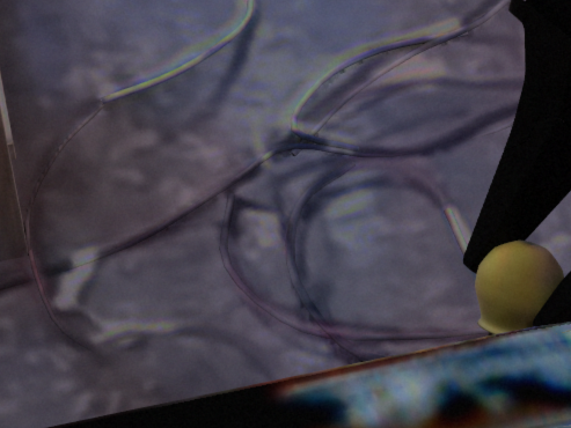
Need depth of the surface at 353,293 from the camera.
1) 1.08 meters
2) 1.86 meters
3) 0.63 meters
2
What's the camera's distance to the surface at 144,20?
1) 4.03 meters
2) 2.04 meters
2
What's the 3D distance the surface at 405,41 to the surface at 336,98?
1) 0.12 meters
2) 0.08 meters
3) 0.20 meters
2
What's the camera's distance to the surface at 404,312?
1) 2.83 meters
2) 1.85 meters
2
